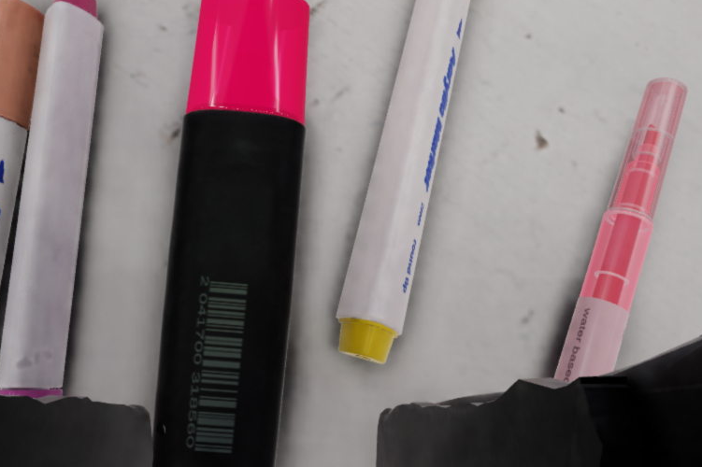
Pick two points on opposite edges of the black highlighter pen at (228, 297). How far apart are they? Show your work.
True size ≈ 2.6 cm
Edge pixels: (164, 291), (291, 303)
Size in the image = √((291 − 164)² + (303 − 291)²) = 128 px
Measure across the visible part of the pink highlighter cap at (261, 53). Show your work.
True size ≈ 2.6 cm
Edge pixels: (195, 47), (307, 58)
Size in the image = √((307 − 195)² + (58 − 47)²) = 113 px
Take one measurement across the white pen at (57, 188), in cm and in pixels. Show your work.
True size ≈ 1.3 cm
Edge pixels: (22, 184), (84, 192)
Size in the image = √((84 − 22)² + (192 − 184)²) = 63 px
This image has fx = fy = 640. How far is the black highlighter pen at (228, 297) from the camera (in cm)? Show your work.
Distance = focal length × true size / size in the image = 640 × 2.6 / 128 = 13.0 cm
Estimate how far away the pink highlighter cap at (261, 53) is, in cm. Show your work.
Distance = focal length × true size / size in the image = 640 × 2.6 / 113 = 14.7 cm
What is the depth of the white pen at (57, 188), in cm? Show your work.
Distance = focal length × true size / size in the image = 640 × 1.3 / 63 = 13.2 cm
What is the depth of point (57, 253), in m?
0.136
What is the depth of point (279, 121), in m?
0.137
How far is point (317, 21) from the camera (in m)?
0.164
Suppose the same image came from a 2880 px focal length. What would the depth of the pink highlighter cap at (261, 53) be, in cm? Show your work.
Distance = focal length × true size / size in the image = 2880 × 2.6 / 113 = 66.3 cm
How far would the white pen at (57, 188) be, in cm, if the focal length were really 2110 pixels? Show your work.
Distance = focal length × true size / size in the image = 2110 × 1.3 / 63 = 43.5 cm
